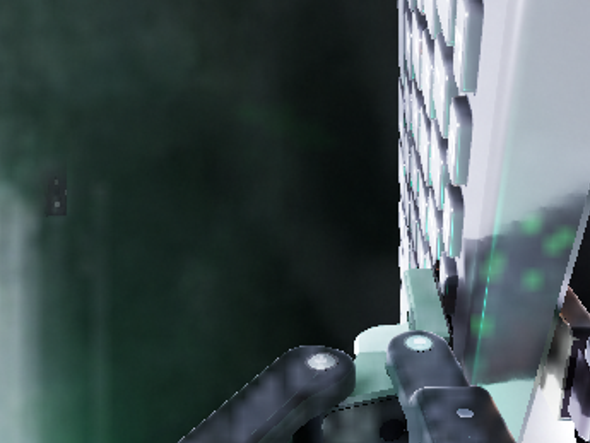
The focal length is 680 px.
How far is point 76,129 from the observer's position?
0.938 feet

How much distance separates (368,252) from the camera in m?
0.39

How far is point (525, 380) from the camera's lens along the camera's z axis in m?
0.14

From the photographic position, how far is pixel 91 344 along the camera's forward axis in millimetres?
299

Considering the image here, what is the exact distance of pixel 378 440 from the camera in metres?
0.12

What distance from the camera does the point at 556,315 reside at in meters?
0.12
